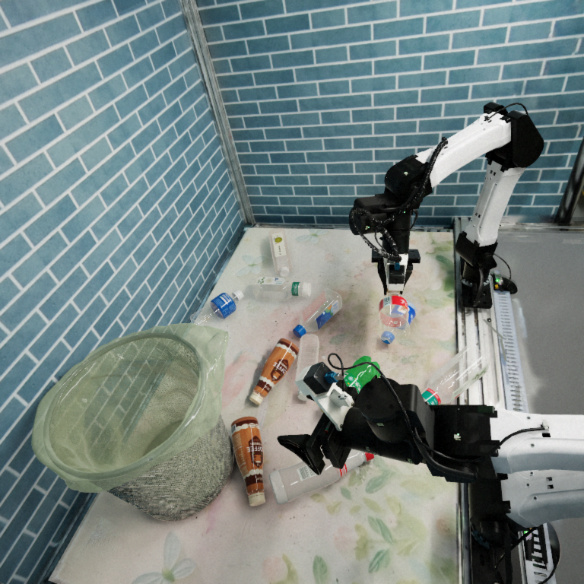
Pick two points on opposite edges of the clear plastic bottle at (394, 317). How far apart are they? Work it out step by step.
Actual size: about 5.8 cm
Edges: (378, 317), (408, 317)
Size in pixels = 408 - 378 = 30 px
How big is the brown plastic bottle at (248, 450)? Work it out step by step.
Actual size: about 14.3 cm
Edges: (242, 417), (256, 492)
Size in pixels = sqrt((256 - 242)^2 + (492 - 417)^2) = 76 px
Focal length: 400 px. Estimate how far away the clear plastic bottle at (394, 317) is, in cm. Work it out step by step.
Distance from the camera = focal length * actual size / size in pixels = 400 * 5.8 / 30 = 77.3 cm
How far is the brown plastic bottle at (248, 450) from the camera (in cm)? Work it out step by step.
Distance from the camera = focal length * actual size / size in pixels = 400 * 14.3 / 76 = 75.3 cm
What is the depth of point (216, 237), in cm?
131.8
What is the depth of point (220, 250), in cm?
135.6
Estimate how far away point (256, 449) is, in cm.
79.3
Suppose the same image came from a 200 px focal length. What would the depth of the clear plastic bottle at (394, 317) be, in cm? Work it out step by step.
Distance from the camera = focal length * actual size / size in pixels = 200 * 5.8 / 30 = 38.7 cm
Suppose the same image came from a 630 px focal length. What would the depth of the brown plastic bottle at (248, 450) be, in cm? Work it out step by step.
Distance from the camera = focal length * actual size / size in pixels = 630 * 14.3 / 76 = 118.5 cm
